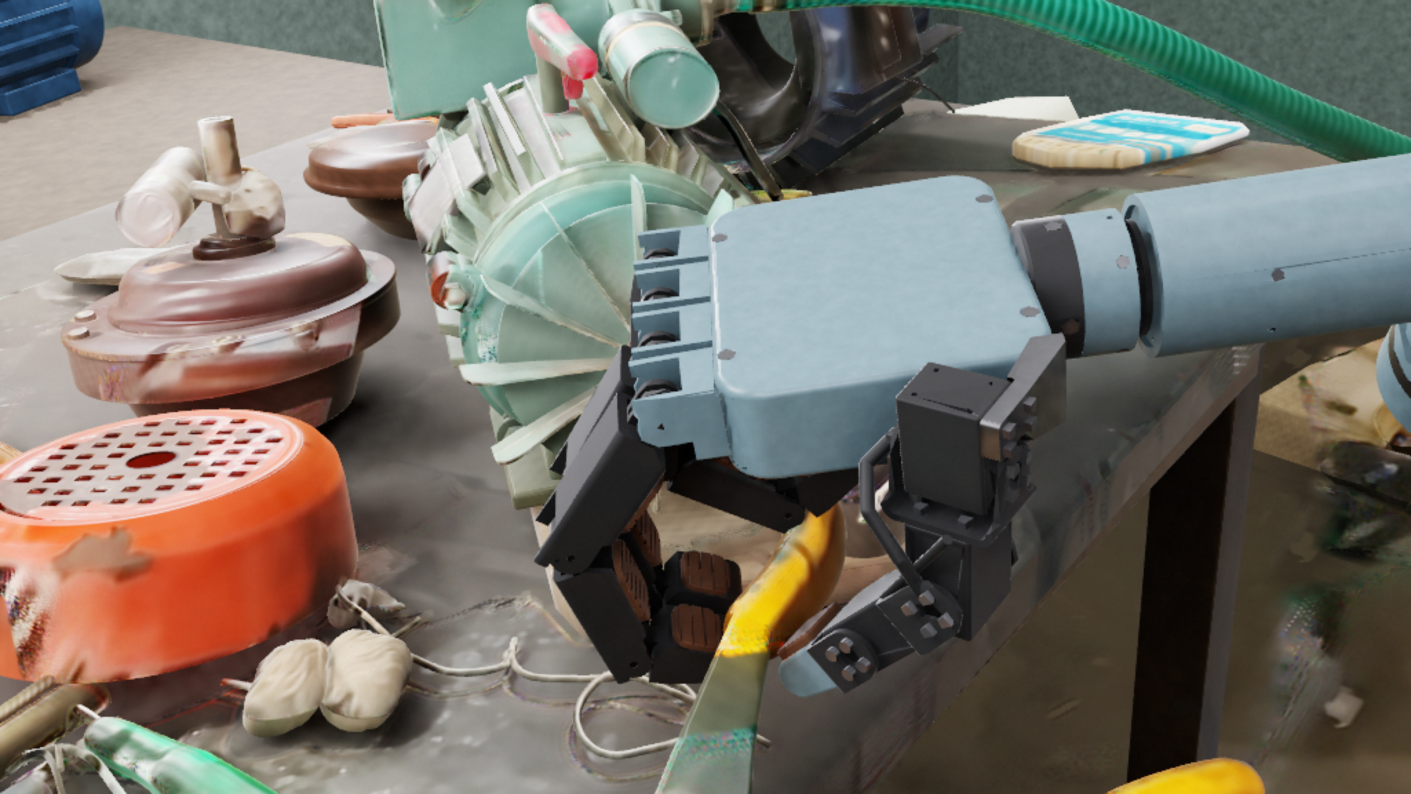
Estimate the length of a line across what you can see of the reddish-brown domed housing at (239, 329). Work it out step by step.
Physical size ≈ 13.5 cm
Opposite edges: (115, 218), (335, 415)
Size in pixels = sqrt((335 - 115)^2 + (415 - 218)^2) = 295 px
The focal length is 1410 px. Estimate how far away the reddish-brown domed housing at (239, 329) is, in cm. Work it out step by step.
Depth = focal length * physical size / size in pixels = 1410 * 13.5 / 295 = 64.5 cm
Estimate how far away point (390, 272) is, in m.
0.704
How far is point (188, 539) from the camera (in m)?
0.493
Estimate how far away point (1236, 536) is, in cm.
102.7
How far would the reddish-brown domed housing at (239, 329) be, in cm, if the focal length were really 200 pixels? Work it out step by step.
Depth = focal length * physical size / size in pixels = 200 * 13.5 / 295 = 9.2 cm
